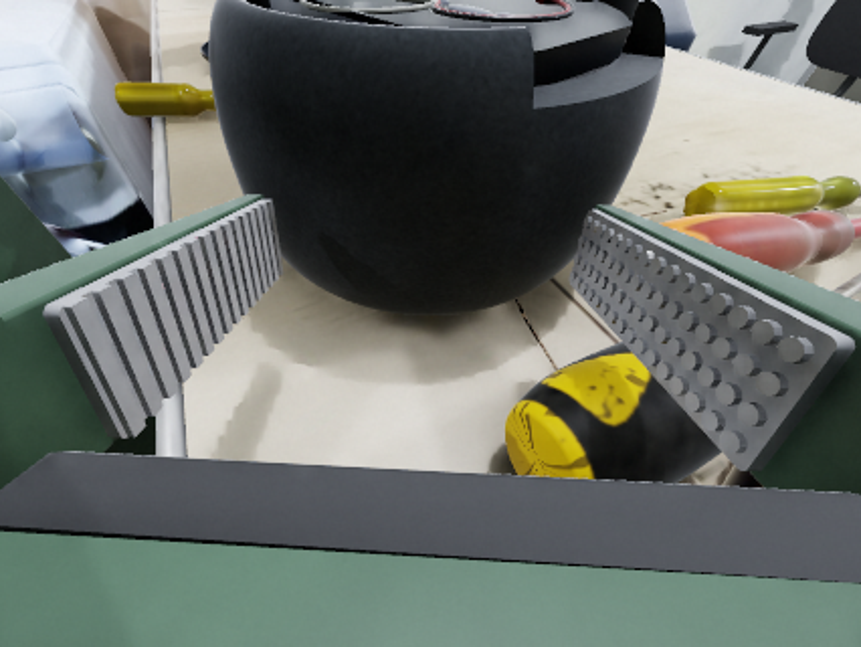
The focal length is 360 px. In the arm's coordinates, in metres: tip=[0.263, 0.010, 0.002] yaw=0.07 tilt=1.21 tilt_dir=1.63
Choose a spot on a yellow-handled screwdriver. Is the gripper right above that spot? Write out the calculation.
Yellow-handled screwdriver: pixel (195, 100)
Where the gripper would land: (418, 315)
Offset right in the image ≈ -0.177 m
Offset up in the image ≈ 0.205 m
Image right, in the arm's axes = (cos(yaw), sin(yaw)) = (cos(0.07), sin(0.07)) = (0.998, 0.070)
Image up, in the arm's axes = (-sin(yaw), cos(yaw)) = (-0.070, 0.998)
Move = offset right × image right + offset up × image up = -0.177 × (0.998, 0.070) + 0.205 × (-0.070, 0.998) = (-0.191, 0.192) m
New position = tip + move = (0.263, 0.010) + (-0.191, 0.192) = (0.072, 0.202) m
Distance to move = √((-0.191)² + 0.192²) = 0.271 m
Lined up (within 0.02 m)? 0.271 ≥ 0.02, so no
